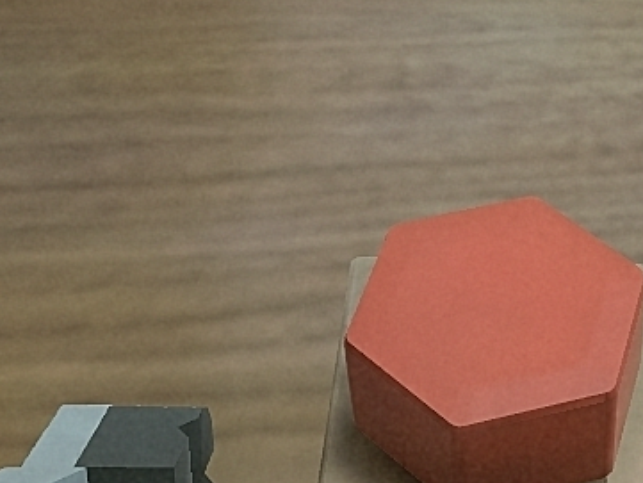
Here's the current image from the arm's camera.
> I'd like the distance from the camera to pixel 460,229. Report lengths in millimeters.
~147 millimeters
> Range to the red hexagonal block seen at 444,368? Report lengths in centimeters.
~13.7 centimeters
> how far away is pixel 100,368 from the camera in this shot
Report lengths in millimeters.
~236 millimeters
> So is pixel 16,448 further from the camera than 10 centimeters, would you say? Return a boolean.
true
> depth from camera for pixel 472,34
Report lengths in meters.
~0.273 meters
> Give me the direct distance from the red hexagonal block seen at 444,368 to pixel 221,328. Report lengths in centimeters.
~10.5 centimeters
